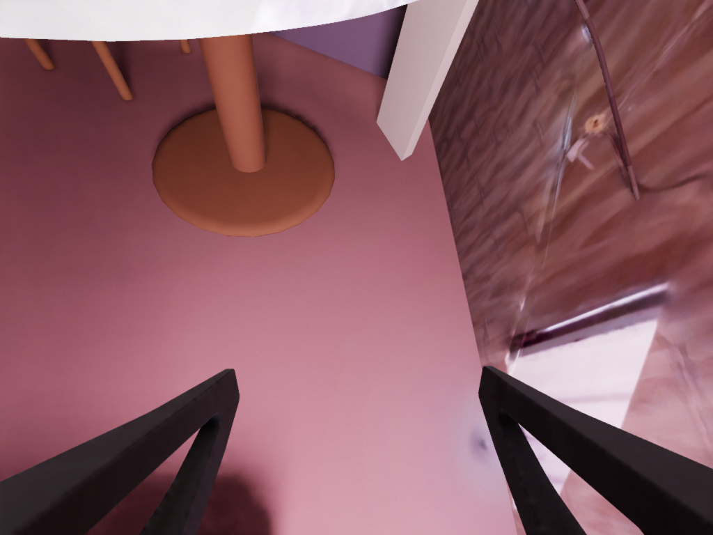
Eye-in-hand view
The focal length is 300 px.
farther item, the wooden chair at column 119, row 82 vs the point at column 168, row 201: the wooden chair at column 119, row 82
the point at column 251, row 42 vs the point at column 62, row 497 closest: the point at column 62, row 497
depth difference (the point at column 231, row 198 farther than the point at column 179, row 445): 85.4 centimetres
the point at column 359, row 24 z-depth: 127.4 centimetres
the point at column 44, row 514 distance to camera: 4.4 centimetres
